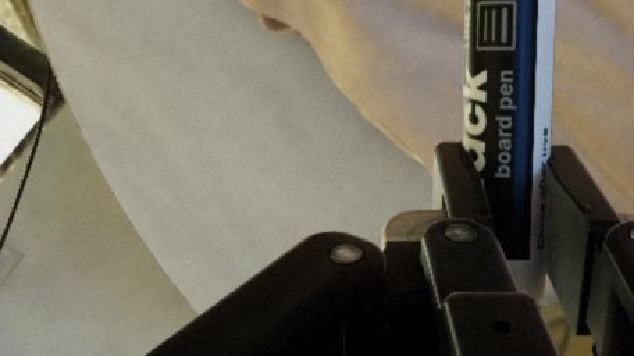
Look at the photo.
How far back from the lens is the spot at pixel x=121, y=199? I'd estimate 0.519 meters.
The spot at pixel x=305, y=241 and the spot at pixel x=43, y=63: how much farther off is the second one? My estimate is 1.801 meters.
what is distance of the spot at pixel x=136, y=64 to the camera It's about 0.388 meters away.
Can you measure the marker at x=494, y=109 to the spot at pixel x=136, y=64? Estimated: 0.266 meters.
